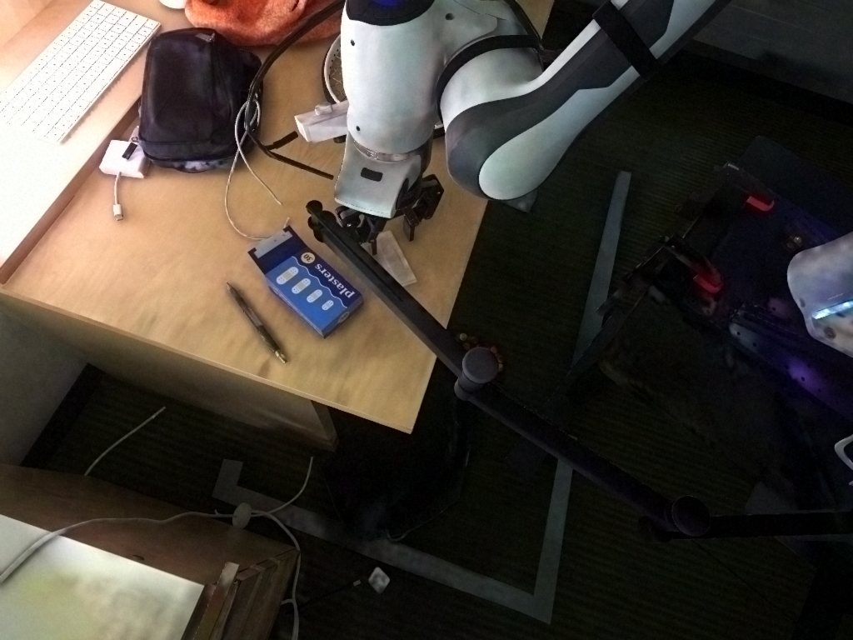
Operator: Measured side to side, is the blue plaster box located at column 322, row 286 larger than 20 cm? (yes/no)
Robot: No
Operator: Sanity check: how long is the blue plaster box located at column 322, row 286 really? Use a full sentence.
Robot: Along its longest axis, the blue plaster box located at column 322, row 286 measures 14.8 cm.
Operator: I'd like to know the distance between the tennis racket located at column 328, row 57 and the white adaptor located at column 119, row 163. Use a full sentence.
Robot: From the tennis racket located at column 328, row 57 to the white adaptor located at column 119, row 163 it is 36.6 cm.
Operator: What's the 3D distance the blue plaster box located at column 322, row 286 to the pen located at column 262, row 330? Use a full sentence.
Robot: The straight-line distance between the blue plaster box located at column 322, row 286 and the pen located at column 262, row 330 is 9.6 cm.
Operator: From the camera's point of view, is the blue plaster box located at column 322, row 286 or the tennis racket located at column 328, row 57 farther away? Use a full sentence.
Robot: Measured from the camera, the farther of the tennis racket located at column 328, row 57 and the blue plaster box located at column 322, row 286 is the tennis racket.
